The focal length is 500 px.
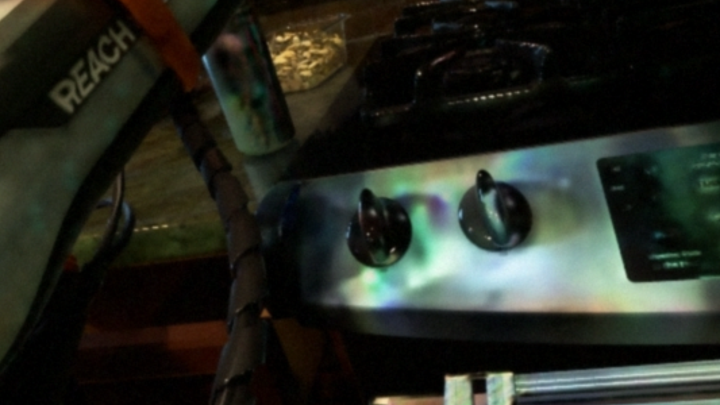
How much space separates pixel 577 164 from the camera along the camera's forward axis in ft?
1.07

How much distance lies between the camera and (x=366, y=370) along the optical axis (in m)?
0.46

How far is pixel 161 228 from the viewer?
408mm

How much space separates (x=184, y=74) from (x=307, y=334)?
0.34 m

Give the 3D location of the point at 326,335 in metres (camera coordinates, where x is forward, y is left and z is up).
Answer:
(0.535, 0.030, -0.134)

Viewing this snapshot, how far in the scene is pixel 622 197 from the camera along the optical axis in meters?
0.31

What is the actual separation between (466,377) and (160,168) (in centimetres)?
38.3

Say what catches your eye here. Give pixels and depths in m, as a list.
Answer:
- grate (424, 15): 0.652 m
- stove knob (370, 230): 0.318 m

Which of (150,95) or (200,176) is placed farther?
(200,176)

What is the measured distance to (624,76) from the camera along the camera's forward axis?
39.0 cm

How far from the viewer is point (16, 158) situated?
158 millimetres

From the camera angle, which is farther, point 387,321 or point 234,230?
point 387,321

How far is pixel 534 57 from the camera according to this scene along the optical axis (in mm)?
390

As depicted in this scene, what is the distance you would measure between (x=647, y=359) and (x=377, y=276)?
24.2 centimetres

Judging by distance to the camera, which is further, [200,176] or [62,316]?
[200,176]

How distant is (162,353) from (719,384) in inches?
13.39

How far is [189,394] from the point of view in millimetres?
401

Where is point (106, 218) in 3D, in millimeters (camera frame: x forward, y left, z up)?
(445, 207, -10)
